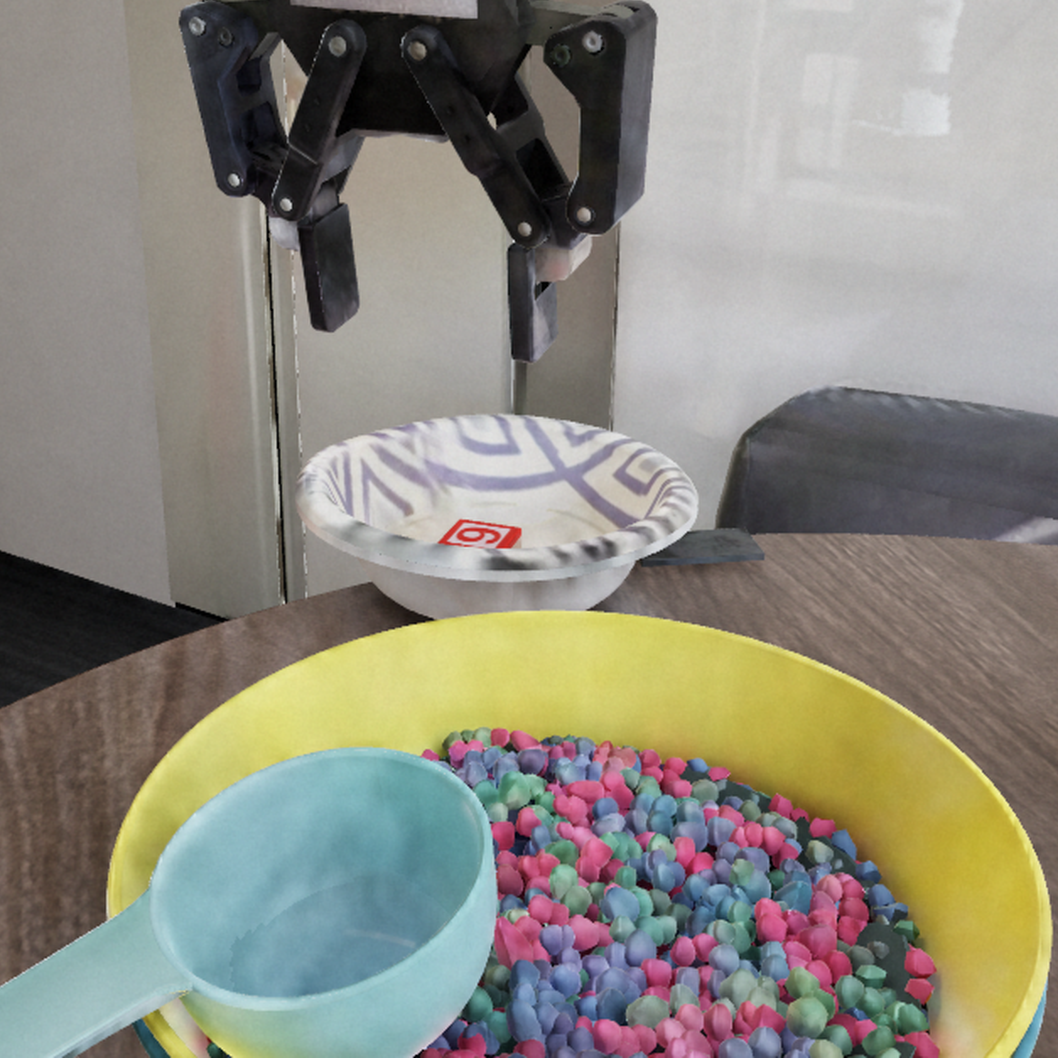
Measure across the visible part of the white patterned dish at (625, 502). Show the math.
True size ≈ 14.0 cm
Edges: (307, 526), (698, 502)
Apparent size = sqrt((698 - 307)^2 + (526 - 502)^2) = 392 px
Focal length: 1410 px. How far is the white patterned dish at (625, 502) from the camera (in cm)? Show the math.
Distance from the camera = focal length * true size / apparent size = 1410 * 14.0 / 392 = 50.4 cm
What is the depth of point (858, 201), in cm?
179.6
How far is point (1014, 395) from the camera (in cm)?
176.1
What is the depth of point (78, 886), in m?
0.373
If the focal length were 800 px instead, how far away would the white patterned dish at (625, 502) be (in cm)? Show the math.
Distance from the camera = focal length * true size / apparent size = 800 * 14.0 / 392 = 28.6 cm
